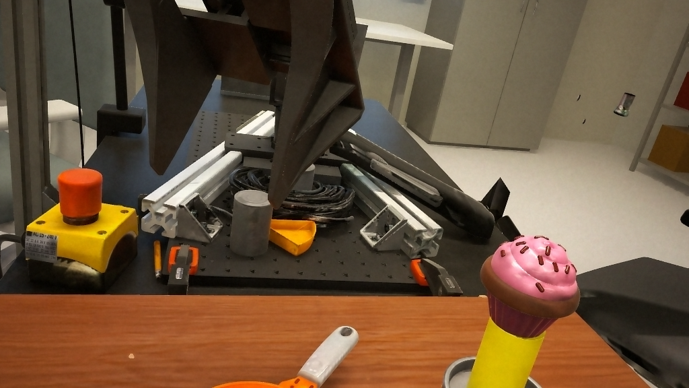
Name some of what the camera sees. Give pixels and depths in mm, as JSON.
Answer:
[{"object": "pink cupcake", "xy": [517, 303], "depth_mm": 259}, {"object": "grey cylinder", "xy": [254, 211], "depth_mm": 556}, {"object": "emergency stop button", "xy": [70, 254], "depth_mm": 479}, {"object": "orange wedge tray", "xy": [293, 235], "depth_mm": 627}]

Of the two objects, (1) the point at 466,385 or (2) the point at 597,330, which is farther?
(2) the point at 597,330

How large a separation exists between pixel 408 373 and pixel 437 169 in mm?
651

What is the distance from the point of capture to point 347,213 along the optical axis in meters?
0.715

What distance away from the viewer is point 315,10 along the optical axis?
0.237 m

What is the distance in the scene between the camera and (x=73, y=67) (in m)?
1.237

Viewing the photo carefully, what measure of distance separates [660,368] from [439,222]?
490mm

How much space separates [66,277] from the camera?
1.606ft

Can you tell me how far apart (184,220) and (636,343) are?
81.6 cm

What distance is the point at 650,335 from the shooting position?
0.968m

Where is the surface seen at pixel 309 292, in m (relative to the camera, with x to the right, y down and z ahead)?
(-0.037, 0.103, 0.558)

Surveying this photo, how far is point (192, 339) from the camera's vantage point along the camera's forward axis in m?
0.393

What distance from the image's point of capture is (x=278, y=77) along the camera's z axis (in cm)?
70.9

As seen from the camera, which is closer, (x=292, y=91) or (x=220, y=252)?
(x=292, y=91)

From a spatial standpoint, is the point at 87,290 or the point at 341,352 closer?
the point at 341,352

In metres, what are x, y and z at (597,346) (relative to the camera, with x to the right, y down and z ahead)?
(0.228, 0.137, 0.475)

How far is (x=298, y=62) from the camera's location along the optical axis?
10.05 inches
